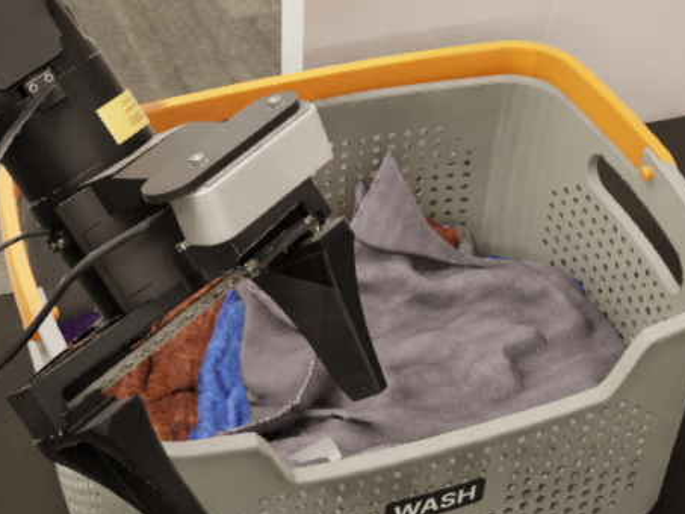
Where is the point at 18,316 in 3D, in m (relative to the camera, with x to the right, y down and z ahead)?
(-0.212, 0.039, 1.344)

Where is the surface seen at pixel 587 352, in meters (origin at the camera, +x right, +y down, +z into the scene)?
(0.147, 0.058, 1.232)

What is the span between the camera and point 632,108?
59.69 inches

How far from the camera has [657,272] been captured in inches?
47.31

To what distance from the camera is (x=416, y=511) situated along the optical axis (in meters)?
1.10

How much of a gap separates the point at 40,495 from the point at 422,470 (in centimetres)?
27.6

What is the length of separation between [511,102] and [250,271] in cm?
48.8

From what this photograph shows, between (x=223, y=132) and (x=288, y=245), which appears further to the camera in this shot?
(x=288, y=245)

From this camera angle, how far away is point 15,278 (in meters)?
1.09

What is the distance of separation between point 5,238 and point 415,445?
0.25m

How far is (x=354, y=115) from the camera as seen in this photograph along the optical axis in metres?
1.24

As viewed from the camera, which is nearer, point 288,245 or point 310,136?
point 310,136

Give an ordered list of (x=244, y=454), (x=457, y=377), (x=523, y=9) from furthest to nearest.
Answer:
(x=523, y=9) > (x=457, y=377) > (x=244, y=454)

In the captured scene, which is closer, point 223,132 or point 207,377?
point 223,132

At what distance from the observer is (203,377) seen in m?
1.22

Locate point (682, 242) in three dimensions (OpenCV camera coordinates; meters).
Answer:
(0.194, -0.008, 1.165)

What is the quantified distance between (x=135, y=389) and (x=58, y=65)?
45.8 cm

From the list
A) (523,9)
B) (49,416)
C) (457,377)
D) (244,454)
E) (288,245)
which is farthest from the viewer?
(523,9)

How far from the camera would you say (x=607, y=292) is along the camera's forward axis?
1.27 metres

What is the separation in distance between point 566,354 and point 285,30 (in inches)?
11.70

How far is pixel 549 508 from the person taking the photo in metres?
1.15

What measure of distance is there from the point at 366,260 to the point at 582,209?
0.14 m

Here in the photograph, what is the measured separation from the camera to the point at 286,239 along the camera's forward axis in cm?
83.3
